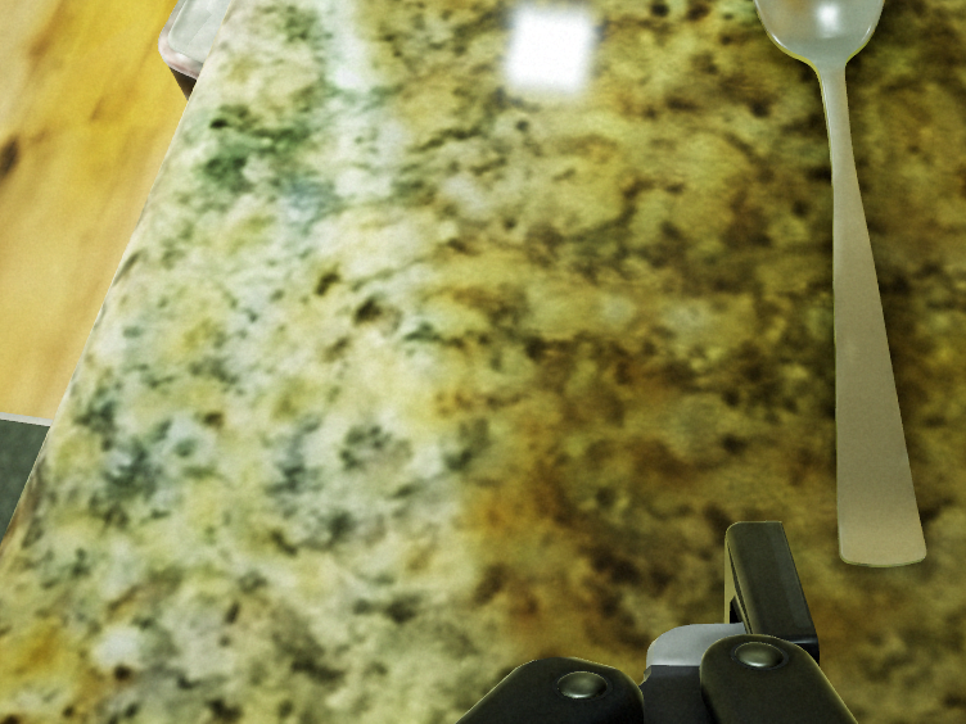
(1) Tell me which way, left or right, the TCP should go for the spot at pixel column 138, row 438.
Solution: Left
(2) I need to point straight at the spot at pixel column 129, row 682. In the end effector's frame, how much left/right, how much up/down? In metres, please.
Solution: Left by 0.130 metres and down by 0.040 metres
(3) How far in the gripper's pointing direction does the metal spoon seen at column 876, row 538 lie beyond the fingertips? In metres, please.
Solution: Around 0.054 metres
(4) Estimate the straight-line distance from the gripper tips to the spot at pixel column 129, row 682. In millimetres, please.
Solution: Around 142 millimetres
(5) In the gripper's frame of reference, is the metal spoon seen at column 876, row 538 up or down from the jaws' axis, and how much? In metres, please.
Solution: Down by 0.014 metres
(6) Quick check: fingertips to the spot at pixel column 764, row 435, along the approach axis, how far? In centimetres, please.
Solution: Around 7.1 centimetres
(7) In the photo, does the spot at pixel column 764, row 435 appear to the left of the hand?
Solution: Yep
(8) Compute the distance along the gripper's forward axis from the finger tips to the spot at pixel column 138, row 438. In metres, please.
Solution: Around 0.073 metres
